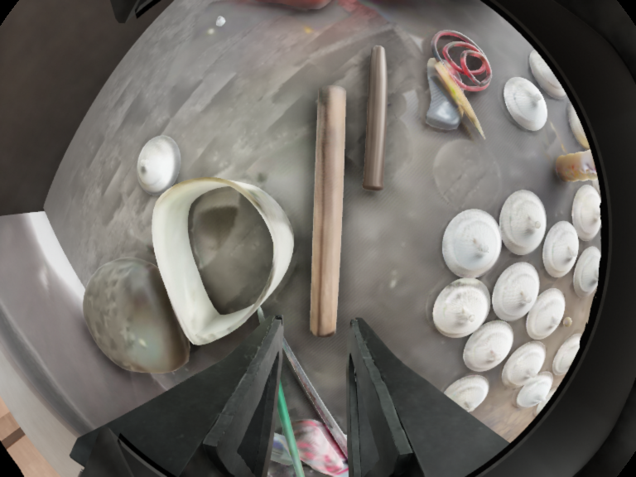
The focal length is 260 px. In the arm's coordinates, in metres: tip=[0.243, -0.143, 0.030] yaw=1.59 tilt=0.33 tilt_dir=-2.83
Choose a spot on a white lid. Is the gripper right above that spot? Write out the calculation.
White lid: pixel (524, 233)
Spot straight below the gripper: (317, 323)
Gap right in the picture ~ 0.089 m
Gap up in the picture ~ 0.042 m
Picture right, in the arm's axes = (cos(yaw), sin(yaw)) = (cos(1.59), sin(1.59)) = (-0.019, 1.000)
Picture up, in the arm's axes = (-sin(yaw), cos(yaw)) = (-1.000, -0.019)
Move = gap right * picture right + gap up * picture up = 0.089 * (-0.019, 1.000) + 0.042 * (-1.000, -0.019) = (-0.044, 0.088) m
Goal = tip + move = (0.243, -0.143) + (-0.044, 0.088) = (0.199, -0.055) m
Length of the move = sqrt((-0.044)**2 + 0.088**2) = 0.098 m
Lined up (within 0.02 m)? 0.098 >= 0.02, so no
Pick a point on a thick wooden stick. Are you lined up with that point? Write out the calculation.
Thick wooden stick: pixel (325, 185)
Spot straight below the gripper: (317, 323)
Gap right in the picture ~ 0.001 m
Gap up in the picture ~ 0.055 m
Picture right, in the arm's axes = (cos(yaw), sin(yaw)) = (cos(1.59), sin(1.59)) = (-0.019, 1.000)
Picture up, in the arm's axes = (-sin(yaw), cos(yaw)) = (-1.000, -0.019)
Move = gap right * picture right + gap up * picture up = 0.001 * (-0.019, 1.000) + 0.055 * (-1.000, -0.019) = (-0.055, 0.000) m
Goal = tip + move = (0.243, -0.143) + (-0.055, 0.000) = (0.188, -0.143) m
Length of the move = sqrt((-0.055)**2 + 0.000**2) = 0.055 m
Lined up (within 0.02 m)? 0.055 >= 0.02, so no
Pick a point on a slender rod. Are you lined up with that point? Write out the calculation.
Slender rod: pixel (374, 124)
Spot straight below the gripper: (317, 323)
Gap right in the picture ~ 0.019 m
Gap up in the picture ~ 0.080 m
Picture right, in the arm's axes = (cos(yaw), sin(yaw)) = (cos(1.59), sin(1.59)) = (-0.019, 1.000)
Picture up, in the arm's axes = (-sin(yaw), cos(yaw)) = (-1.000, -0.019)
Move = gap right * picture right + gap up * picture up = 0.019 * (-0.019, 1.000) + 0.080 * (-1.000, -0.019) = (-0.080, 0.017) m
Goal = tip + move = (0.243, -0.143) + (-0.080, 0.017) = (0.163, -0.126) m
Length of the move = sqrt((-0.080)**2 + 0.017**2) = 0.082 m
Lined up (within 0.02 m)? 0.082 >= 0.02, so no
